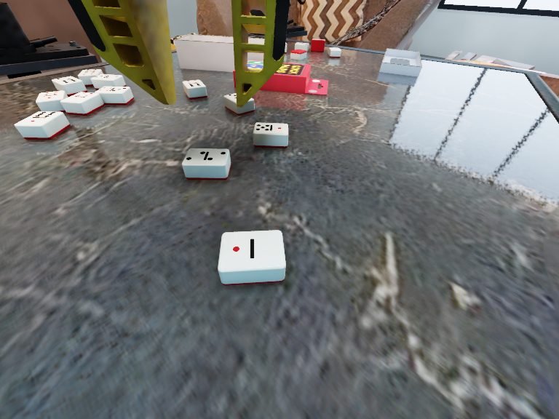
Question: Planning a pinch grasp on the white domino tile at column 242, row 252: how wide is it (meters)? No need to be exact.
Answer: 0.03

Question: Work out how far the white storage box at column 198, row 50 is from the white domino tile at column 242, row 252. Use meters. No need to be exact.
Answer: 0.38

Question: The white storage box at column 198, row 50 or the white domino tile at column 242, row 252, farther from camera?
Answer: white storage box

